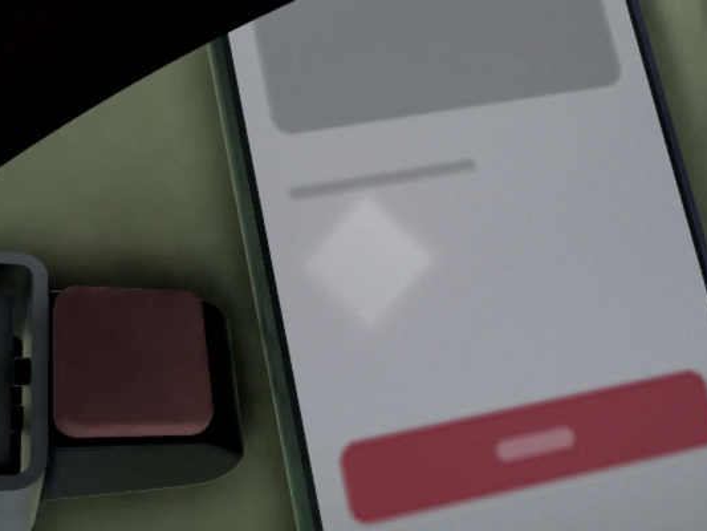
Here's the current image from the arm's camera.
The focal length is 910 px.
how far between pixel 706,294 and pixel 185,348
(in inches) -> 3.4 inches
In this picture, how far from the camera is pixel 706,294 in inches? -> 5.9 inches
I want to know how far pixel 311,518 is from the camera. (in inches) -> 5.4 inches
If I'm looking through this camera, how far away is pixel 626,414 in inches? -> 5.7 inches
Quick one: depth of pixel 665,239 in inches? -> 6.0 inches
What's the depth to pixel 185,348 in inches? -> 5.0 inches
